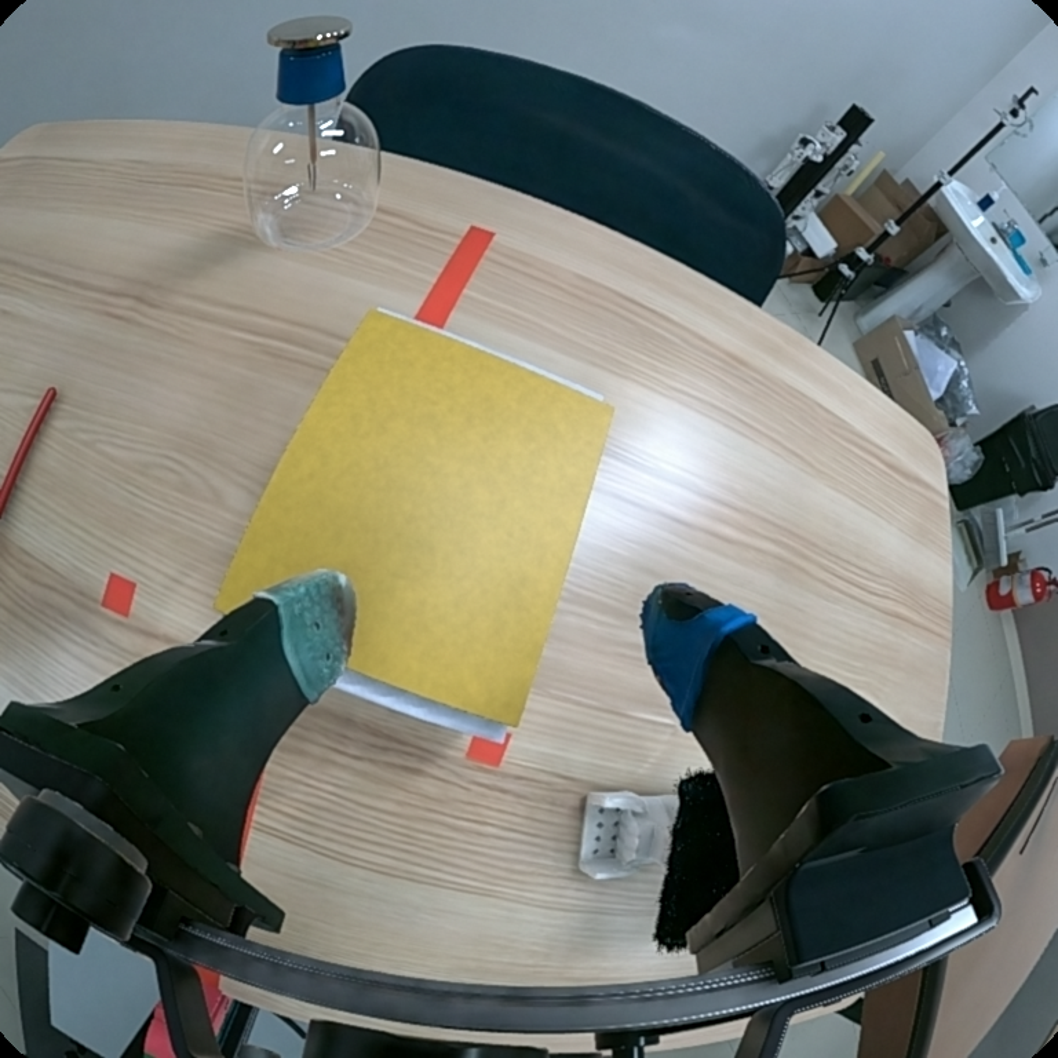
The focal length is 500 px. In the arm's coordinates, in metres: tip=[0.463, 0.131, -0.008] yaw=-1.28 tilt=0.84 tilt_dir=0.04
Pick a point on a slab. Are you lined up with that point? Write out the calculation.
Slab: pixel (433, 521)
Spot straight below the gripper: (469, 603)
Error right in the picture ≈ -0.015 m
Error up in the picture ≈ 0.027 m
Picture right, in the arm's axes = (cos(yaw), sin(yaw)) = (cos(-1.28), sin(-1.28)) = (0.287, -0.958)
Picture up, in the arm's axes = (-sin(yaw), cos(yaw)) = (0.958, 0.287)
Move = error right × picture right + error up × picture up = -0.015 × (0.287, -0.958) + 0.027 × (0.958, 0.287) = (0.022, 0.022) m
Target = tip + move = (0.463, 0.131) + (0.022, 0.022) = (0.485, 0.153) m
Length of the move = √(0.022² + 0.022²) = 0.031 m
Lined up (within 0.02 m)? 0.031 ≥ 0.02, so no
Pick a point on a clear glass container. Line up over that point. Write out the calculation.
Clear glass container: pixel (332, 157)
Spot straight below the gripper: (469, 603)
Error right in the picture ≈ -0.100 m
Error up in the picture ≈ 0.243 m
Picture right, in the arm's axes = (cos(yaw), sin(yaw)) = (cos(-1.28), sin(-1.28)) = (0.287, -0.958)
Picture up, in the arm's axes = (-sin(yaw), cos(yaw)) = (0.958, 0.287)
Move = error right × picture right + error up × picture up = -0.100 × (0.287, -0.958) + 0.243 × (0.958, 0.287) = (0.204, 0.166) m
Target = tip + move = (0.463, 0.131) + (0.204, 0.166) = (0.667, 0.297) m
Length of the move = √(0.204² + 0.166²) = 0.263 m
Lined up before moving (within 0.02 m)? 0.263 ≥ 0.02, so no
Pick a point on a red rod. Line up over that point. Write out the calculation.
Red rod: pixel (53, 390)
Spot straight below the gripper: (469, 603)
Error right in the picture ≈ -0.278 m
Error up in the picture ≈ 0.115 m
Picture right, in the arm's axes = (cos(yaw), sin(yaw)) = (cos(-1.28), sin(-1.28)) = (0.287, -0.958)
Picture up, in the arm's axes = (-sin(yaw), cos(yaw)) = (0.958, 0.287)
Move = error right × picture right + error up × picture up = -0.278 × (0.287, -0.958) + 0.115 × (0.958, 0.287) = (0.030, 0.299) m
Target = tip + move = (0.463, 0.131) + (0.030, 0.299) = (0.493, 0.430) m
Length of the move = √(0.030² + 0.299²) = 0.301 m
Lined up before moving (within 0.02 m)? 0.301 ≥ 0.02, so no
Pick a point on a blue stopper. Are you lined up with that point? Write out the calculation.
Blue stopper: pixel (313, 40)
Spot straight below the gripper: (469, 603)
Error right in the picture ≈ -0.116 m
Error up in the picture ≈ 0.255 m
Picture right, in the arm's axes = (cos(yaw), sin(yaw)) = (cos(-1.28), sin(-1.28)) = (0.287, -0.958)
Picture up, in the arm's axes = (-sin(yaw), cos(yaw)) = (0.958, 0.287)
Move = error right × picture right + error up × picture up = -0.116 × (0.287, -0.958) + 0.255 × (0.958, 0.287) = (0.211, 0.184) m
Target = tip + move = (0.463, 0.131) + (0.211, 0.184) = (0.674, 0.315) m
Length of the move = √(0.211² + 0.184²) = 0.280 m
Lined up (within 0.02 m)? 0.280 ≥ 0.02, so no
